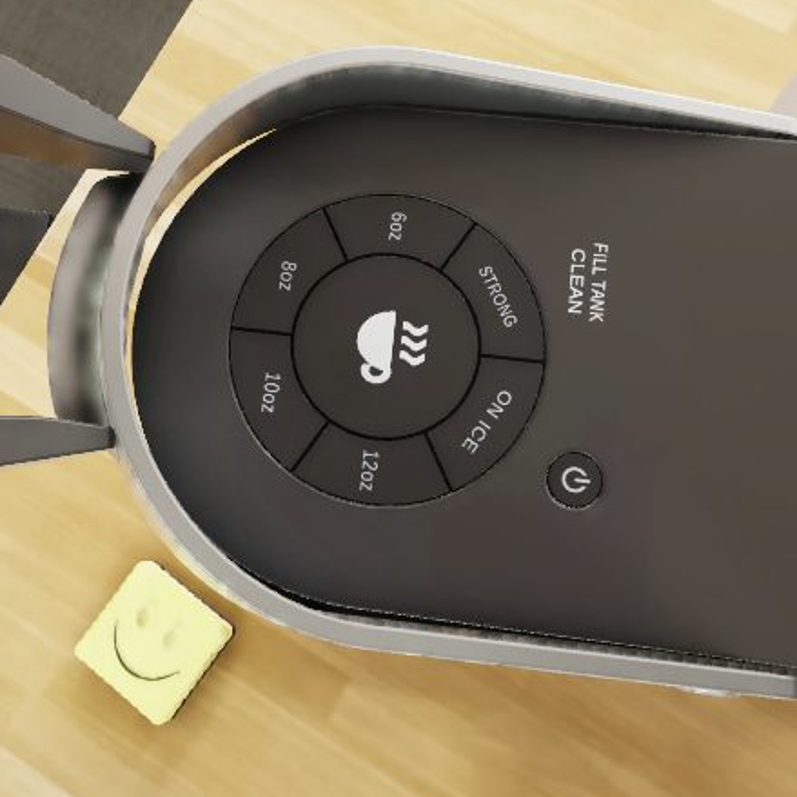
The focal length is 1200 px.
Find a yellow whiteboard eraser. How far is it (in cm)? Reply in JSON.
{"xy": [140, 647], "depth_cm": 52.6}
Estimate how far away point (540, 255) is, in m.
0.255
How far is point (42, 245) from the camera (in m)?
0.603
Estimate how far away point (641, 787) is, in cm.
50.6
